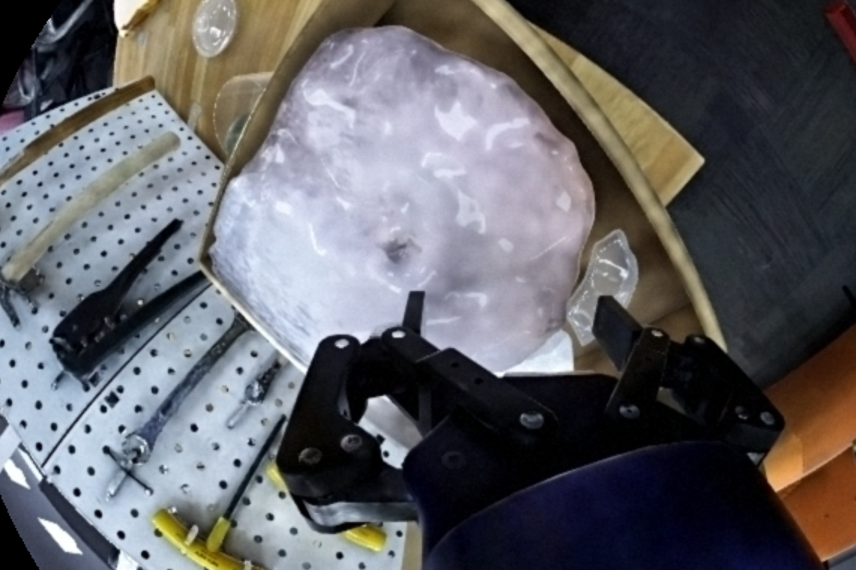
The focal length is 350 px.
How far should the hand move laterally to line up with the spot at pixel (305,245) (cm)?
10.5 centimetres left to line up with the spot at pixel (305,245).
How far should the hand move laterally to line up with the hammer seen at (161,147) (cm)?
34.9 centimetres left to line up with the hammer seen at (161,147).
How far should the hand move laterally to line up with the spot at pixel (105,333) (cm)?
33.2 centimetres left to line up with the spot at pixel (105,333).
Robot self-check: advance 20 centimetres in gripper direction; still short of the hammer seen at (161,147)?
no
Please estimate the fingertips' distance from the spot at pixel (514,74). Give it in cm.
11.1 centimetres, roughly.
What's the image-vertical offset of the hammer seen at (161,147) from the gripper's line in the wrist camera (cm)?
12.0 centimetres up in the wrist view.
